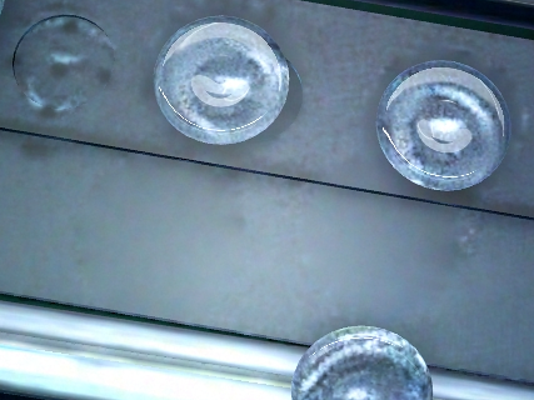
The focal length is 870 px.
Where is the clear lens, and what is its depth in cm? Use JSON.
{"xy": [343, 389], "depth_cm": 23.4}
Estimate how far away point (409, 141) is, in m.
0.242
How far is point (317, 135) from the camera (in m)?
0.249
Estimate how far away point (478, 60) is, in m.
0.257
